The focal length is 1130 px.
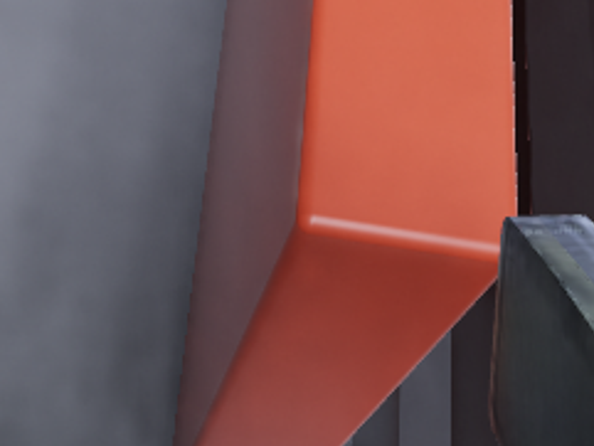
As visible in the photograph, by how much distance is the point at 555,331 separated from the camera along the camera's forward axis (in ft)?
0.289

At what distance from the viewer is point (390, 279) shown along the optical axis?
21.2cm

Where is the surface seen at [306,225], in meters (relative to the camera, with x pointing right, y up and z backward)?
(0.002, 0.000, -0.196)

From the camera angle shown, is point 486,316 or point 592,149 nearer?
point 592,149

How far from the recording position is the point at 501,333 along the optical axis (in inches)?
4.08

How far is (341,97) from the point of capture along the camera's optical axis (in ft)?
0.681

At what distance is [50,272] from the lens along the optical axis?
1.443ft

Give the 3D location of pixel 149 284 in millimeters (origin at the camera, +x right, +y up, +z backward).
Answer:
(-58, -24, -446)

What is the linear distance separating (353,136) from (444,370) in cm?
17.4

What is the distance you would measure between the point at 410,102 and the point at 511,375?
0.115 m

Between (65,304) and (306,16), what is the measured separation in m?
0.242

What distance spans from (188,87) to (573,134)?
246 mm

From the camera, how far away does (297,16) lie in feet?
0.786

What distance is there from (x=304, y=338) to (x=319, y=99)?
0.059 metres

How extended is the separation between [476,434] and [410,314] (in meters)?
0.114

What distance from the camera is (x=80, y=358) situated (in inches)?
16.84

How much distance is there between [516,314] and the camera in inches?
3.88

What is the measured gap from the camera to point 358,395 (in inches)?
10.78

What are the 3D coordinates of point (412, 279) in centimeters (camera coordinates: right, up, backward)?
(2.1, -1.0, -21.1)
